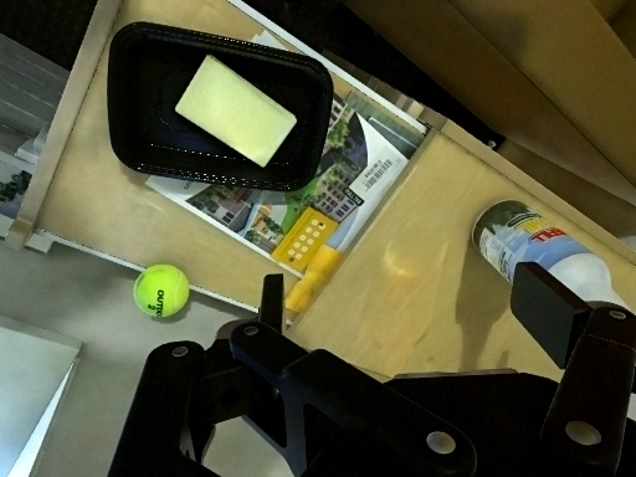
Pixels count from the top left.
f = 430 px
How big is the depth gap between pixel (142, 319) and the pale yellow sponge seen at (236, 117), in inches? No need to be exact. ~7 inches
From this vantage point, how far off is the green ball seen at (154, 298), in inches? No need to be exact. ~20 inches
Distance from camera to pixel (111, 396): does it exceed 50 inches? No
